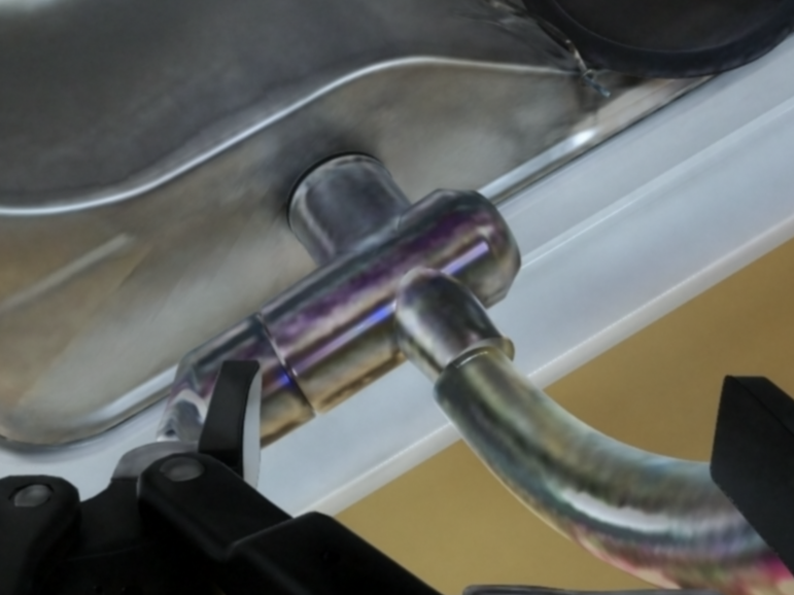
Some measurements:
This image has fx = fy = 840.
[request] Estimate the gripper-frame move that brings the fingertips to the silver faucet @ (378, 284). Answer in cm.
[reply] In the end effector's own frame, reaching the silver faucet @ (378, 284) takes a move of 0.9 cm left, 2.7 cm down and 14.3 cm forward.
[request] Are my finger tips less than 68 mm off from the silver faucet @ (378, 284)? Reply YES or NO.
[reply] NO
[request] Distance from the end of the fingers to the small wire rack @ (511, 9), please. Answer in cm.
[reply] The distance from the fingertips to the small wire rack @ (511, 9) is 29.4 cm.
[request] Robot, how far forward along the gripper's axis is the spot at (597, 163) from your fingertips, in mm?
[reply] The approach depth from the fingertips to the spot at (597, 163) is about 274 mm.
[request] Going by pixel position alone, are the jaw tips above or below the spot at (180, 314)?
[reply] The jaw tips appear below the spot at (180, 314) in the photo.
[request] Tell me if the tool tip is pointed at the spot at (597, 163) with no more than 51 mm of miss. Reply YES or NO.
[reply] NO
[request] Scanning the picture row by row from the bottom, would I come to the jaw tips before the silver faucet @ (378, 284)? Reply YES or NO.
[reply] YES.
